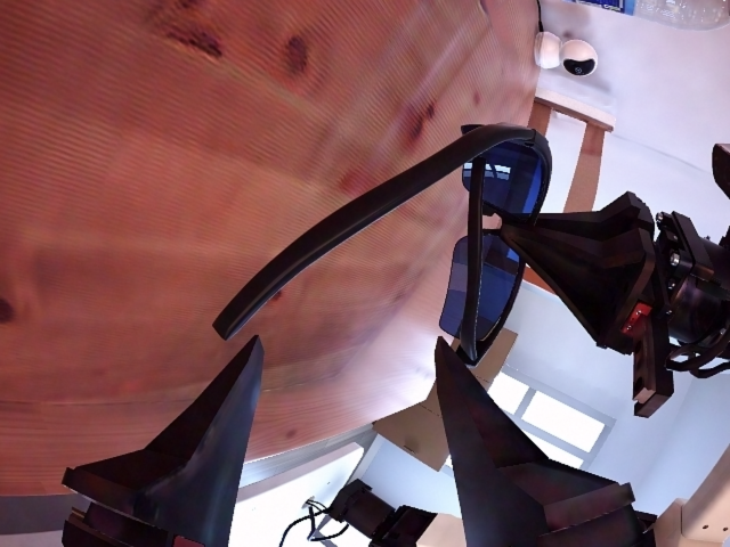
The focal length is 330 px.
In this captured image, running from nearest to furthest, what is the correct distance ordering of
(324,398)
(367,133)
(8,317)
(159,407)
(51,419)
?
(8,317), (51,419), (159,407), (367,133), (324,398)

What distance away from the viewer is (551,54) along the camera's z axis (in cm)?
43.0

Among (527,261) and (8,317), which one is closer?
(8,317)

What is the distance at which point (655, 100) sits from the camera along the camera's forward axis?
42.1 cm

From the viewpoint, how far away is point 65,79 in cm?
6.8

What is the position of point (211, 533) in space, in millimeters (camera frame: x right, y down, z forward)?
(-48, 82, 73)

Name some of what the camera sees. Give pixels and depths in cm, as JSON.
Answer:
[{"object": "chair", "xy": [586, 161], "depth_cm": 55.5}, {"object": "sunglasses", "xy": [524, 168], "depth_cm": 14.3}]

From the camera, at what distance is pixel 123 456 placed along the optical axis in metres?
0.061

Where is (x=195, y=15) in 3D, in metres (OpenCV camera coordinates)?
(-0.070, -0.107, 0.095)

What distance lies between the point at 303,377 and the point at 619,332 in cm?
23.7

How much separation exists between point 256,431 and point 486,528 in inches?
8.77

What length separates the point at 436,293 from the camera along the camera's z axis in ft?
1.518

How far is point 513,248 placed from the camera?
0.171 metres

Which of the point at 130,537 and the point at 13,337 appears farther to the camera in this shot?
the point at 13,337

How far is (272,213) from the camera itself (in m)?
0.179

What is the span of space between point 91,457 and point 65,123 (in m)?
0.174

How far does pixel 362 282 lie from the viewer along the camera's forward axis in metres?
0.287

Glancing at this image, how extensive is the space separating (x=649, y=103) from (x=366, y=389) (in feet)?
2.517
